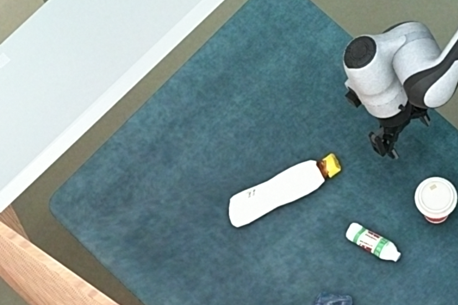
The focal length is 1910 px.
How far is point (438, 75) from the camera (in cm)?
353.6
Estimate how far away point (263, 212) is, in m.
4.038
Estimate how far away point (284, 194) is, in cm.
403.2
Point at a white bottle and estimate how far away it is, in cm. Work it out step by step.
Position in the image: (288, 179)
Edges: (229, 215), (326, 167)
Apparent span = sqrt((326 - 229)^2 + (215 - 167)^2) = 108 px
Real span ≈ 23.0 cm
Depth = focal length * real span / apparent span = 1910 * 23.0 / 108 = 406.8 cm
